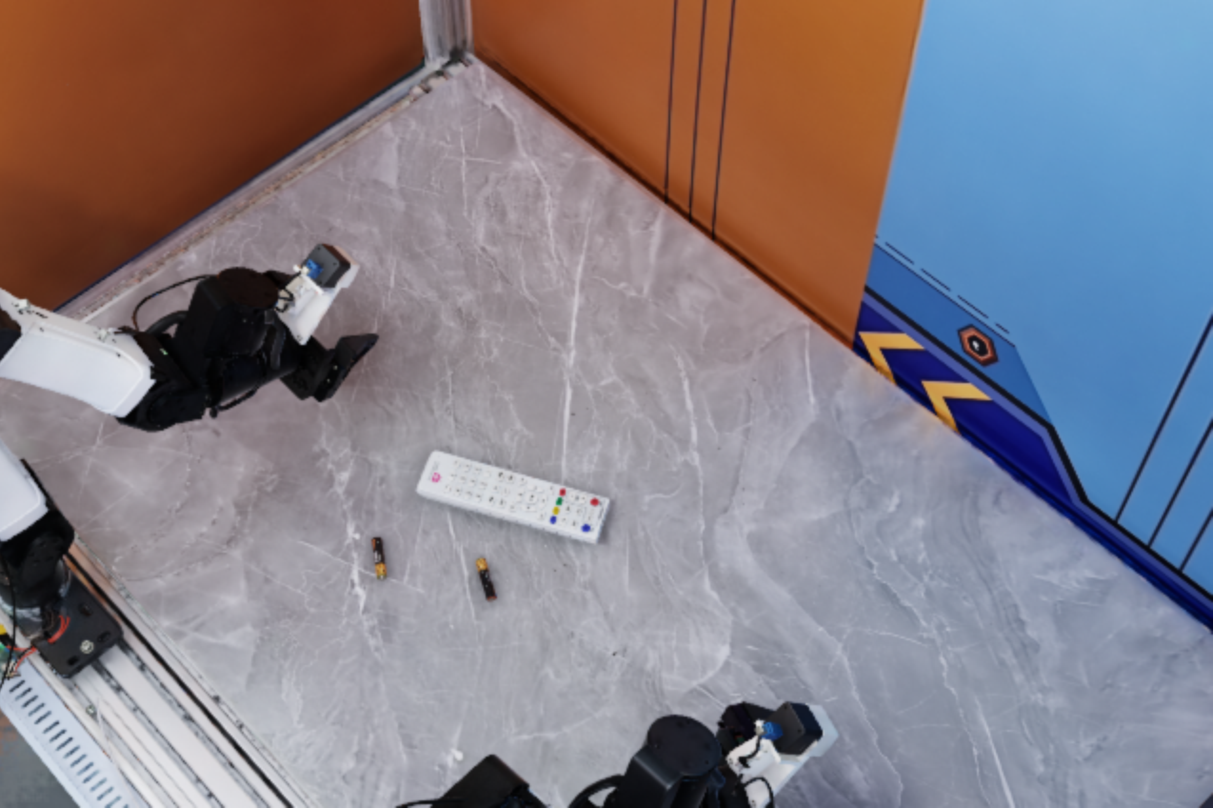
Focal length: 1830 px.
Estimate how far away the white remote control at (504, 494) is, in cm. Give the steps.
Physical size: about 18.3 cm
Edge pixels: (423, 472), (603, 522)
Apparent size = sqrt((603 - 423)^2 + (522 - 472)^2) = 187 px
Distance from the camera = focal length * physical size / apparent size = 1830 * 18.3 / 187 = 179.1 cm
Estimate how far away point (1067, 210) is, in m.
1.530
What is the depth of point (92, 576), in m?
1.782
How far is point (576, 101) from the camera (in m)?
2.067
